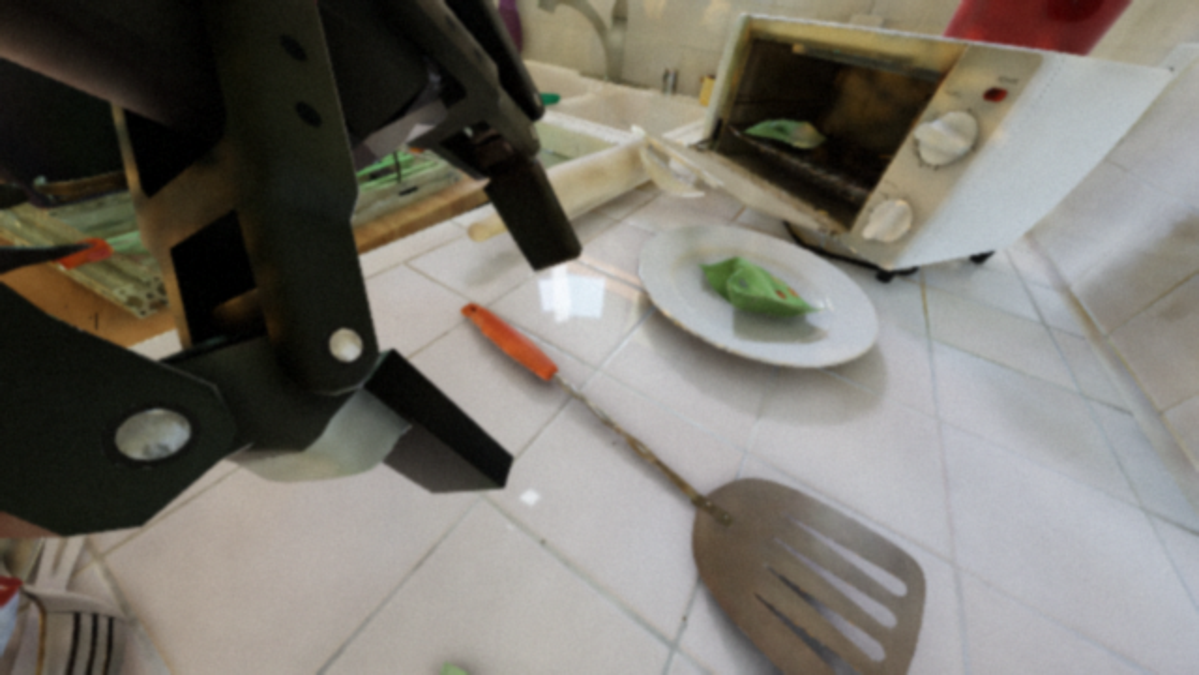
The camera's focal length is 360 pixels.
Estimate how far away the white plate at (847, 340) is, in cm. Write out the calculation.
True span: about 20.4 cm
Edges: (639, 256), (876, 336)
Apparent span = sqrt((876 - 639)^2 + (336 - 256)^2) = 250 px
Depth = focal length * true span / apparent span = 360 * 20.4 / 250 = 29.4 cm
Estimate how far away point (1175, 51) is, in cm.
44.0
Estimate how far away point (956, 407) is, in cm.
27.2
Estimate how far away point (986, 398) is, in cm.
28.3
